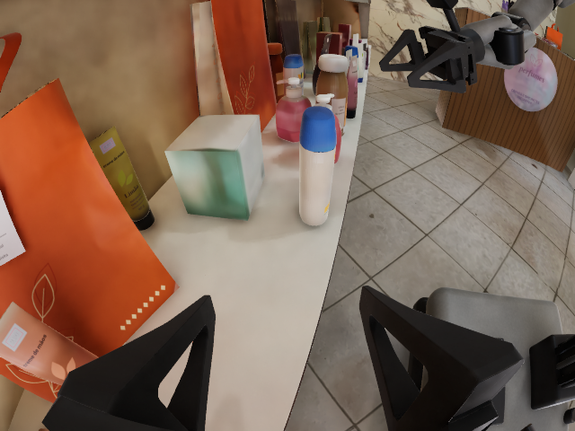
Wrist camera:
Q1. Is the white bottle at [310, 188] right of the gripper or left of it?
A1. right

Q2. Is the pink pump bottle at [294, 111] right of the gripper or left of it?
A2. right

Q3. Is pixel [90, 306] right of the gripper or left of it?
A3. left

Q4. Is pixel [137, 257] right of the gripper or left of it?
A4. left

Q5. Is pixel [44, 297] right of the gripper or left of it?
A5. left

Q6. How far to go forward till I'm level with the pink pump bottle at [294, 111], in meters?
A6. 0.355

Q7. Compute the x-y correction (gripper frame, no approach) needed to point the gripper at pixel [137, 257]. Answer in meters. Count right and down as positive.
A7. -0.134, 0.034

